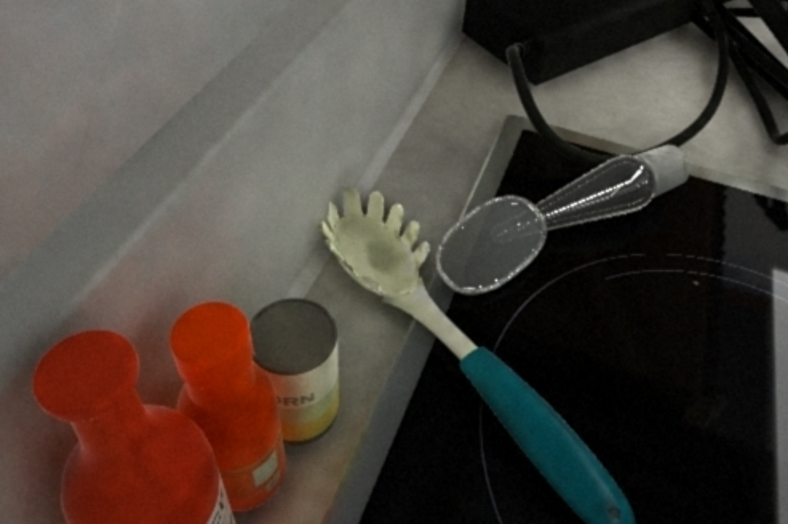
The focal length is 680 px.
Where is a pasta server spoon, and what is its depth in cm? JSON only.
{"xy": [352, 246], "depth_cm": 28.9}
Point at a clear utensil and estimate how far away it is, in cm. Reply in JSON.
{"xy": [467, 254], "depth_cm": 27.3}
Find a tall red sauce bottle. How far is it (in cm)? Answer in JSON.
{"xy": [171, 510], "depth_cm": 14.7}
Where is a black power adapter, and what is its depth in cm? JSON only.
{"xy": [552, 16], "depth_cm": 38.8}
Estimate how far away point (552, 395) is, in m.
0.243
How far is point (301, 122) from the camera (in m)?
0.231
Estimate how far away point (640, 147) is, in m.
0.354
